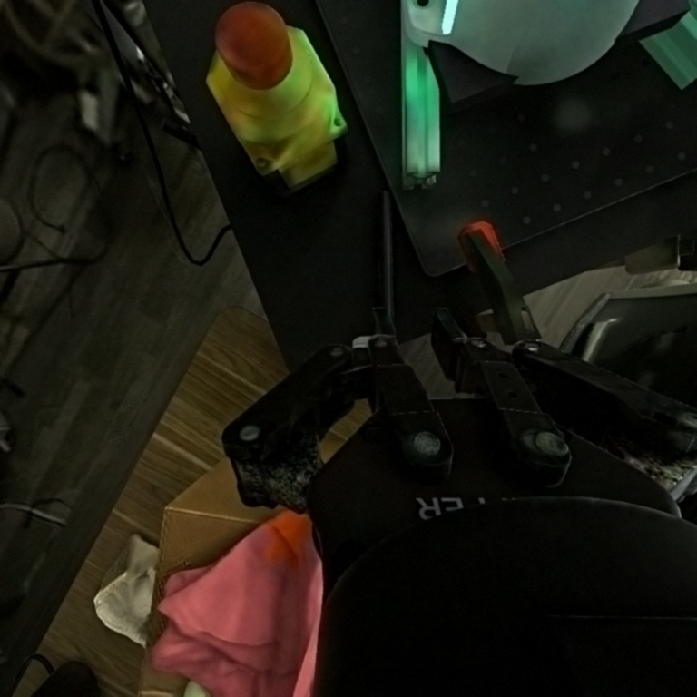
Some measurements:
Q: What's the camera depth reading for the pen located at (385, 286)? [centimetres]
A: Somewhere near 27 centimeters.
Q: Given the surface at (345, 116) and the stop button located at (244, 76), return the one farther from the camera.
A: The farther one is the surface at (345, 116).
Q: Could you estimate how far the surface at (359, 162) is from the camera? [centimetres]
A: 28 centimeters from the camera.
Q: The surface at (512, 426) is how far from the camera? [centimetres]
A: Depth: 8 centimeters.
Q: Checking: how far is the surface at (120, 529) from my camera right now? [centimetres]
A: Somewhere near 58 centimeters.
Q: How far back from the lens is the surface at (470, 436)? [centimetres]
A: Estimated at 9 centimeters.
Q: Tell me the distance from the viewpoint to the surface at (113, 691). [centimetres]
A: Looks like 59 centimeters.
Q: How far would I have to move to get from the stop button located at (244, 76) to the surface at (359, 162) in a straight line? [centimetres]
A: The distance is about 11 centimeters.
